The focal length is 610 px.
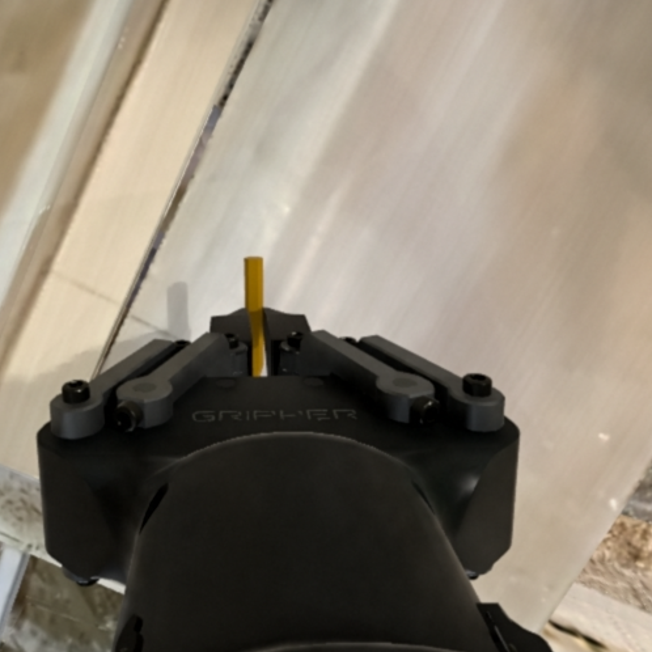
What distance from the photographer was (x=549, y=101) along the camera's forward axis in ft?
0.852

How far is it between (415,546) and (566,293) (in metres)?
0.230

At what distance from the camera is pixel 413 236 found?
27.1cm

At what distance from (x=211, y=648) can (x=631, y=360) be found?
27.5 centimetres

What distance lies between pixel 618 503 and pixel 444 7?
233 mm

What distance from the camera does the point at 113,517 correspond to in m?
0.103

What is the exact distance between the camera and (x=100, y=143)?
0.246 m

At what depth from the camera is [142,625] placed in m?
0.069

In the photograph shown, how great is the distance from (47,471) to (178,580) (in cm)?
5.4

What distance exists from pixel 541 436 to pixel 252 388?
0.201 m

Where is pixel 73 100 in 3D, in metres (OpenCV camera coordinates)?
(-0.101, -0.091, 0.221)

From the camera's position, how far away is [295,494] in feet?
0.259

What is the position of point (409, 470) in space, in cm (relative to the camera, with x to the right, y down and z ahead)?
(1.2, 2.2, 10.3)

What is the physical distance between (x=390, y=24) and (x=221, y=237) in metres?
0.114

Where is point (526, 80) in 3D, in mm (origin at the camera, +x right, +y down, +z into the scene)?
(81, -103, 256)

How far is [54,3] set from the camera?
8.26 inches

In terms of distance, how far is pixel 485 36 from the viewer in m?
0.249

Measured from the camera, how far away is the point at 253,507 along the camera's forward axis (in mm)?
77
